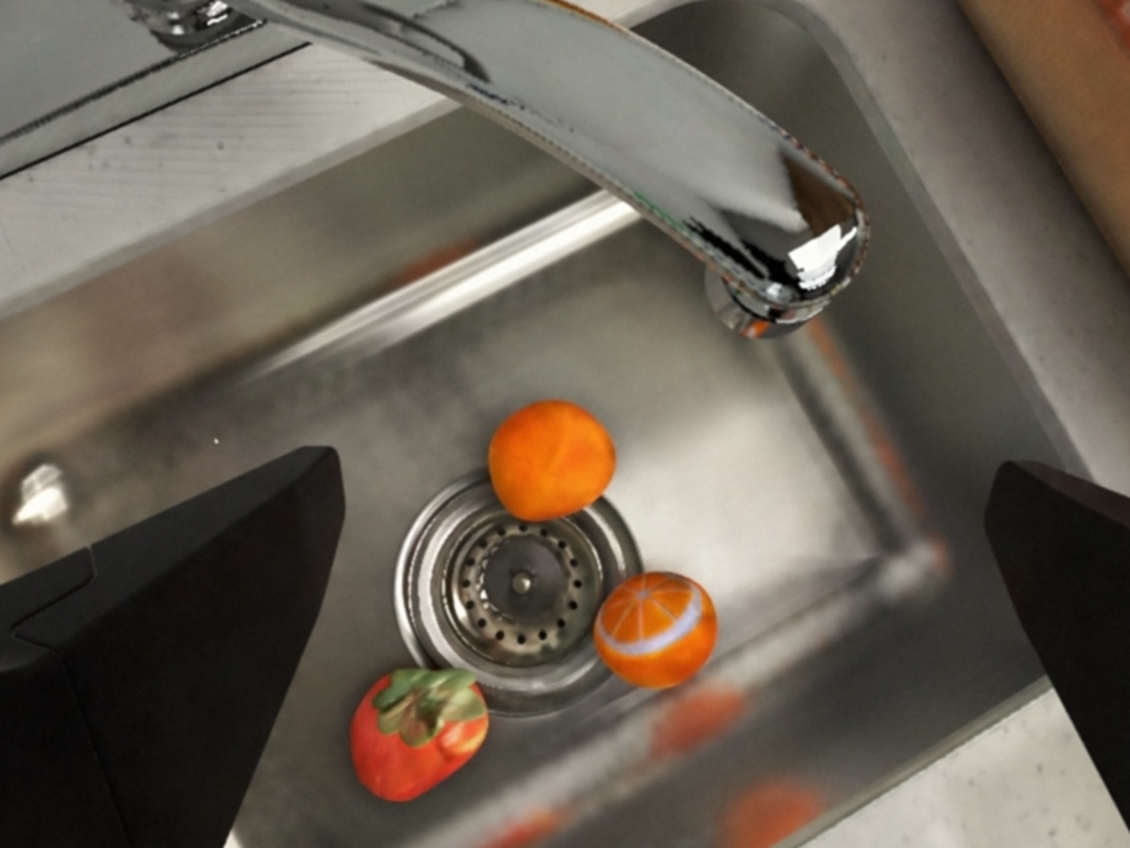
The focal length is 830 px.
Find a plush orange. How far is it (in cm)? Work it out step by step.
Pixel: (551, 442)
Opposite edges: (494, 487), (606, 431)
Size in pixels = √((606 − 494)² + (487 − 431)²) = 125 px
Actual size ≈ 5.7 cm
Depth = focal length × actual size ÷ size in pixels = 830 × 5.7 ÷ 125 = 37.8 cm
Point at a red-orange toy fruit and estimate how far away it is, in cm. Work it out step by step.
Pixel: (389, 749)
Opposite edges: (350, 734), (484, 734)
Size in pixels = 484 − 350 = 134 px
Actual size ≈ 6.1 cm
Depth = focal length × actual size ÷ size in pixels = 830 × 6.1 ÷ 134 = 37.8 cm
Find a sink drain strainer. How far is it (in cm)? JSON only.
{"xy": [488, 592], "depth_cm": 43.8}
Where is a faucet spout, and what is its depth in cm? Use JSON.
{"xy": [531, 53], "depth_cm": 13.6}
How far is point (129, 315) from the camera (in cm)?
31.8
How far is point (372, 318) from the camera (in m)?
0.409
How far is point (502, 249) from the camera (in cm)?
41.7
